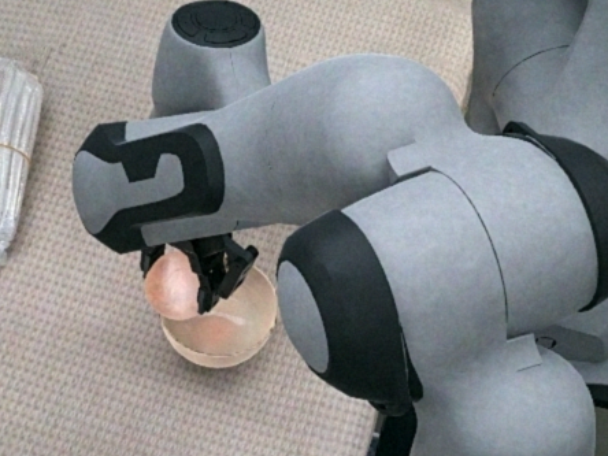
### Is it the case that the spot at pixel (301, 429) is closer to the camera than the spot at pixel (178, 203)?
No.

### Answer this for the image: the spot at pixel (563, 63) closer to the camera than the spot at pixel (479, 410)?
No.

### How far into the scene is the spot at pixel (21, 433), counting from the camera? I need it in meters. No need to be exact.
About 1.7 m.

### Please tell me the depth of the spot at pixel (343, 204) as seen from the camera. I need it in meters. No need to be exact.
About 1.1 m.

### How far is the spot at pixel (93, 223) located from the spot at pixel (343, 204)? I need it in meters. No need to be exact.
About 0.3 m.

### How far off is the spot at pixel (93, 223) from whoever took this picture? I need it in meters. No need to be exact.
About 1.4 m.

